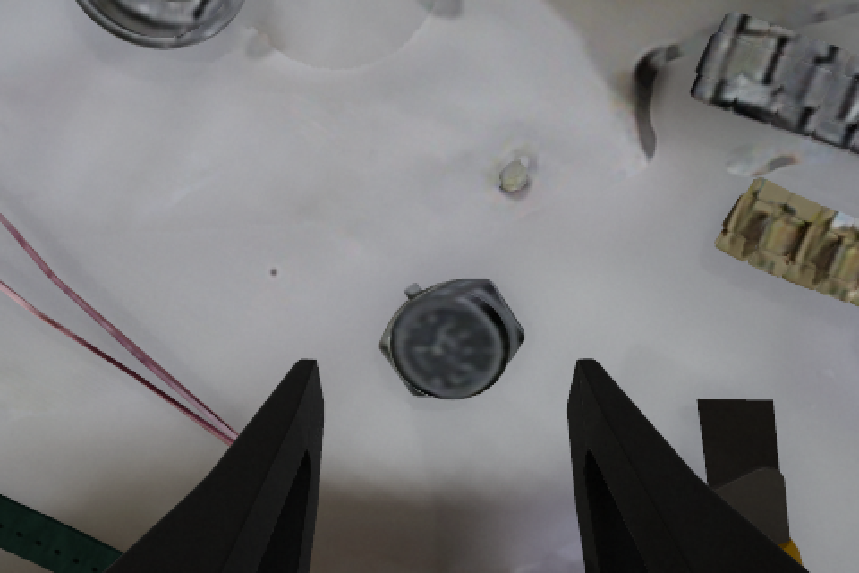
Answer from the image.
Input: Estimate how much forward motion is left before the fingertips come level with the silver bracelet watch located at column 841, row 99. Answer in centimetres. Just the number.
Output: 4.0
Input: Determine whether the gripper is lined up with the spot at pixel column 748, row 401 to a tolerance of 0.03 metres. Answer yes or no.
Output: no
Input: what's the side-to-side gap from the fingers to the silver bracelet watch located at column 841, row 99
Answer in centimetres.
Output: right: 7.4
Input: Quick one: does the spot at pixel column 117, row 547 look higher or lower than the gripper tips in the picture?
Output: lower
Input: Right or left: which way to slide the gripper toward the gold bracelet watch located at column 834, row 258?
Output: right
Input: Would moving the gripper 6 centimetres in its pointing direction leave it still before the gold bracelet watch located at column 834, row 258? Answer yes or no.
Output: no
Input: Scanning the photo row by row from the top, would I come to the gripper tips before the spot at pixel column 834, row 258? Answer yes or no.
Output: no
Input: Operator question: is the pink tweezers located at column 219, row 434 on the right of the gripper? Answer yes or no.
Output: no
